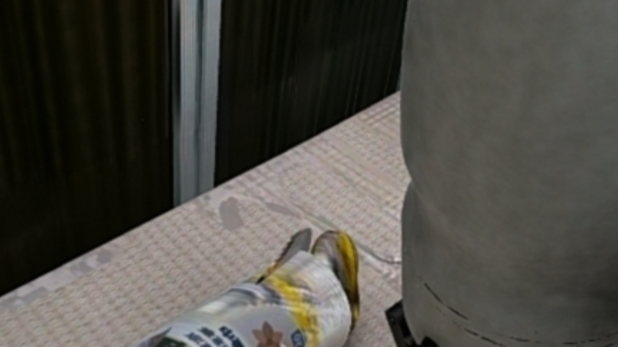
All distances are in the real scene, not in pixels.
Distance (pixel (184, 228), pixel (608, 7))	0.448 m
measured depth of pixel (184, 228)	0.543 m
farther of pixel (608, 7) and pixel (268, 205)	pixel (268, 205)
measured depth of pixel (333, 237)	0.450 m
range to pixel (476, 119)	0.161 m
